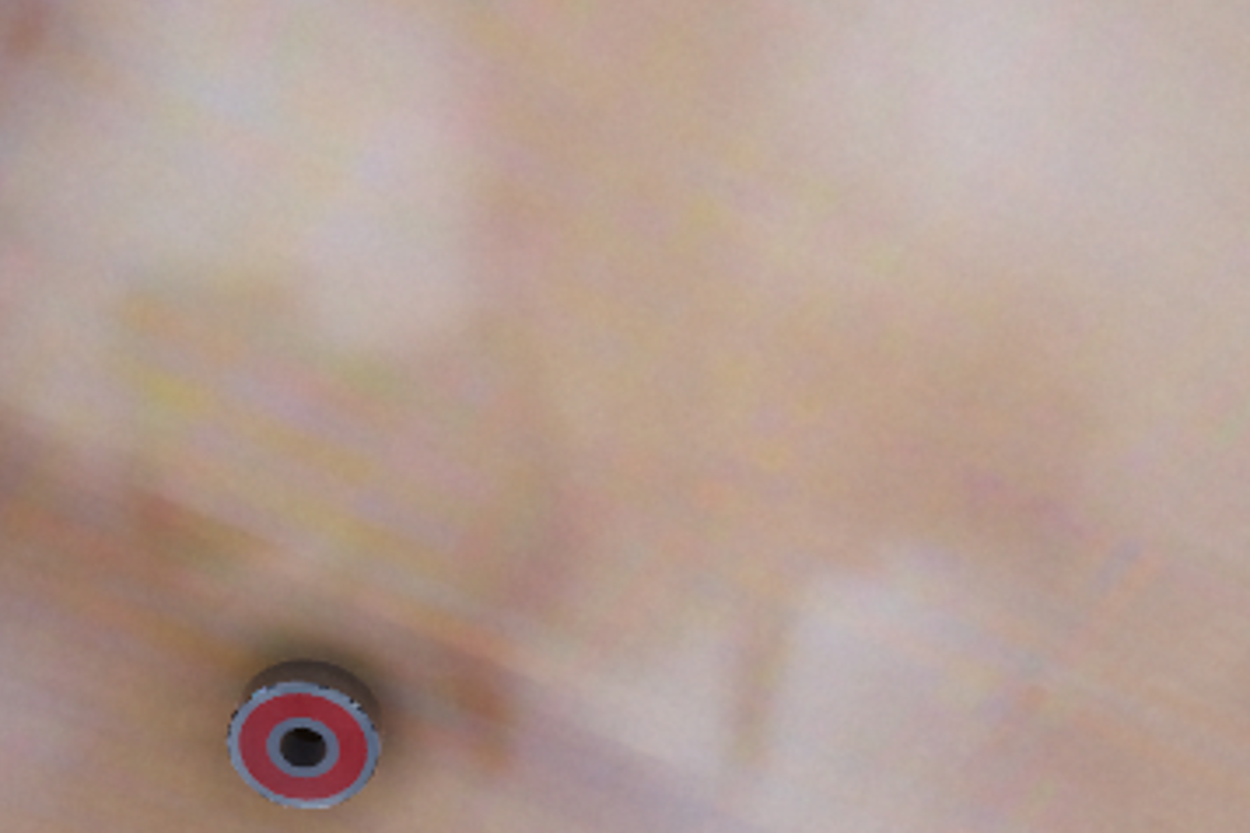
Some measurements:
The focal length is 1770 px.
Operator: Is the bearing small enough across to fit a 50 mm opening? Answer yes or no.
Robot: Yes.
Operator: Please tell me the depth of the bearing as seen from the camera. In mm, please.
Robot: 218 mm.
